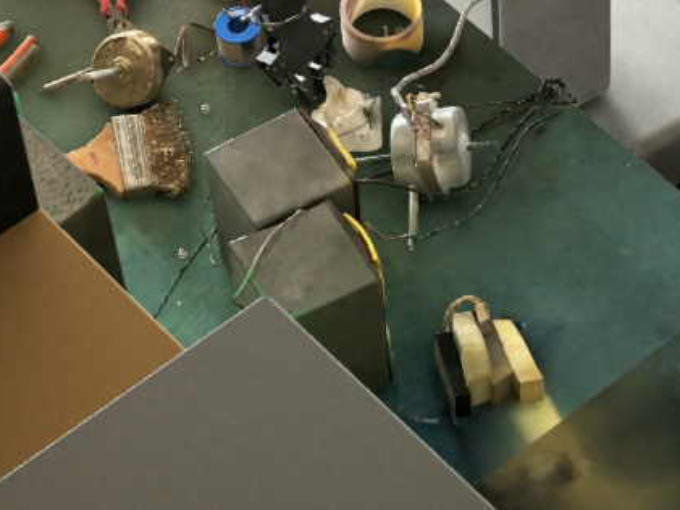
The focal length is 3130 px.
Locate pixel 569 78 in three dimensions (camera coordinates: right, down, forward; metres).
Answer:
(0.277, -0.214, 3.782)

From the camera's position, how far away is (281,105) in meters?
3.186

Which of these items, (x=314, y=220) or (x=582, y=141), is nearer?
(x=314, y=220)

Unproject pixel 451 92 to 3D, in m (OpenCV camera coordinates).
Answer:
(0.113, -0.165, 3.182)

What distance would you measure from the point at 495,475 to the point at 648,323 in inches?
8.87

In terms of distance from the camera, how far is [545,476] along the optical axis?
2892mm

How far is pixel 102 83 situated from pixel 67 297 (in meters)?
1.307

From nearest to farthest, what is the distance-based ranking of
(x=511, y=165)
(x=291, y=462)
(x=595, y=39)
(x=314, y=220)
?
(x=291, y=462) < (x=314, y=220) < (x=511, y=165) < (x=595, y=39)

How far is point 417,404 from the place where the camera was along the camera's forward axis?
2.951 metres

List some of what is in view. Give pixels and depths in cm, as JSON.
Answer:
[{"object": "silver motor", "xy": [444, 165], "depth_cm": 303.7}, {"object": "wide paint brush", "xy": [136, 171], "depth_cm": 311.9}, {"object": "small transformer", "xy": [480, 351], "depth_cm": 292.5}, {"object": "masking tape roll", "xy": [357, 4], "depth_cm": 323.6}]

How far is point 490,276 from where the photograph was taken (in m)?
3.037

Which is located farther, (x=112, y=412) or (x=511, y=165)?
(x=511, y=165)

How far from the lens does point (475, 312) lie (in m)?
2.963

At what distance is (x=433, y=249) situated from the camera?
10.044 feet

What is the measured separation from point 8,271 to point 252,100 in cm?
130.4

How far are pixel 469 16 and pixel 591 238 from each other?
2.362ft

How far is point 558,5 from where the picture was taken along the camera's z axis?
12.032ft

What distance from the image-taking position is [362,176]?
122.95 inches
